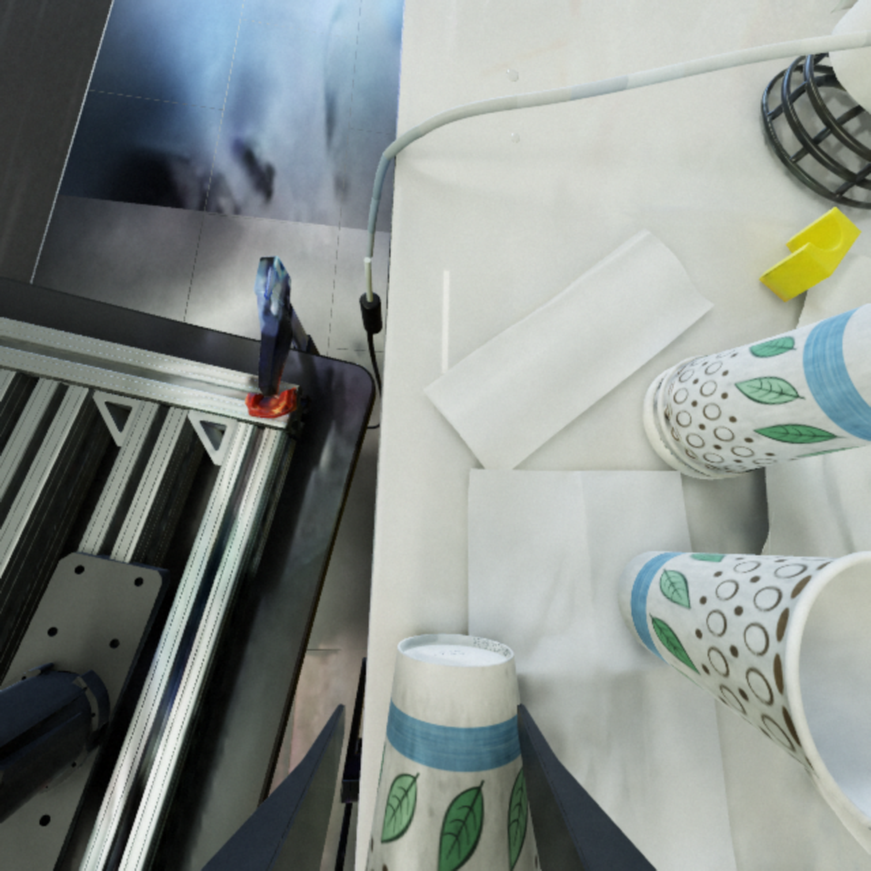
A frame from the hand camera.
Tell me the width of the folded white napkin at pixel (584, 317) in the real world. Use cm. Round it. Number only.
8
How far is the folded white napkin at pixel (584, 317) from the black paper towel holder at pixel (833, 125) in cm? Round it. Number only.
28
